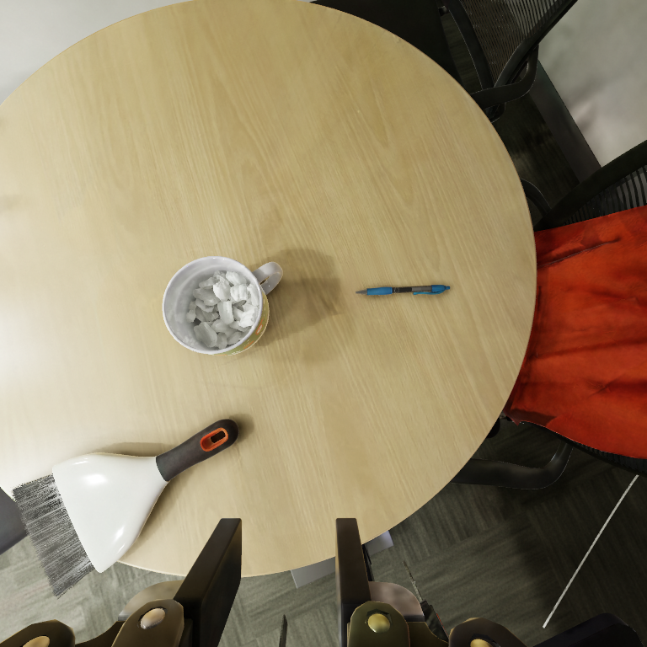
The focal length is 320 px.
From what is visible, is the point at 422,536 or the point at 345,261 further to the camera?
the point at 422,536

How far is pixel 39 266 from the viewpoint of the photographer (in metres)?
0.471

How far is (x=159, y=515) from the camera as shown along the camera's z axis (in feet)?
1.372

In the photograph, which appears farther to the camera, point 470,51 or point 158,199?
point 470,51

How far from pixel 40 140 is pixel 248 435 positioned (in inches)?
22.54

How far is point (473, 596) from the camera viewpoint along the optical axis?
1058 mm

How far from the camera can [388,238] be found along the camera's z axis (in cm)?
48.5

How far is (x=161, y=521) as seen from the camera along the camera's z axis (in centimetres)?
41.7

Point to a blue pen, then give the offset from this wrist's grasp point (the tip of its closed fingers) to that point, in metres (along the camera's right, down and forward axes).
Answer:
[412, 289], offset (0.142, -0.127, 0.354)

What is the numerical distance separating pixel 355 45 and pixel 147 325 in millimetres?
579

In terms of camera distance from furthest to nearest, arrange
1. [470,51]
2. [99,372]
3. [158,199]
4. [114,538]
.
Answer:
[470,51]
[158,199]
[99,372]
[114,538]

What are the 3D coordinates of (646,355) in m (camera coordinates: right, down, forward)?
(0.379, 0.038, 0.369)

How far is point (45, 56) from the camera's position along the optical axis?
1.127m

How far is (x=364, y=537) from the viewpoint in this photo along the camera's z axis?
0.417 meters

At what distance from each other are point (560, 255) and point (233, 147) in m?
0.569

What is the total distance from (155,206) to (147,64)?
26.0 cm

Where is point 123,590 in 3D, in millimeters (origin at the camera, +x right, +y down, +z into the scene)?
(-665, 886, 1047)

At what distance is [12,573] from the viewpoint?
1.051 metres
